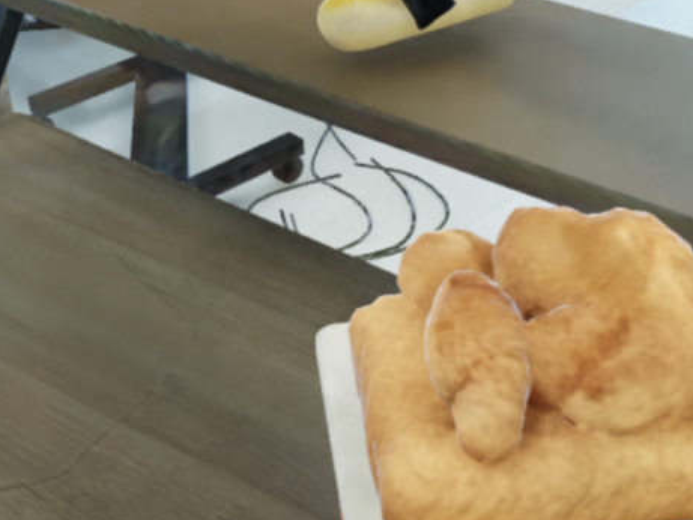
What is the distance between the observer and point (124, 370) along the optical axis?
23.92 inches

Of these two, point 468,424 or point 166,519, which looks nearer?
point 468,424

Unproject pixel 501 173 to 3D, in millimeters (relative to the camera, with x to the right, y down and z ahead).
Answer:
(63, -35, 514)

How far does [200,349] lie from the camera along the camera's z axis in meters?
0.618

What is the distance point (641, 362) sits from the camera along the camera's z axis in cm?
33.8

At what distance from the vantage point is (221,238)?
27.45 inches

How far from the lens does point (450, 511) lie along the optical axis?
342 millimetres

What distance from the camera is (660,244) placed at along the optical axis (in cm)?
36.3

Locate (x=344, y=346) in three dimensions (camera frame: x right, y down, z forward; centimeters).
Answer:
(0.0, 2.9, 43.8)

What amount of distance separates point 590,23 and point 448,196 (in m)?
1.421

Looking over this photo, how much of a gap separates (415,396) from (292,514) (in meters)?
0.181

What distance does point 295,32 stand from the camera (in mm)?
613

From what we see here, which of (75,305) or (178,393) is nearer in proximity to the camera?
(178,393)

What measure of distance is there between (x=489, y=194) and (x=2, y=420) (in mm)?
1509

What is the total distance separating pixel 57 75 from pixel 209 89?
12.08 inches

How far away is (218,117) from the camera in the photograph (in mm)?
2286

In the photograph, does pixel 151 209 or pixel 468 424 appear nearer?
pixel 468 424
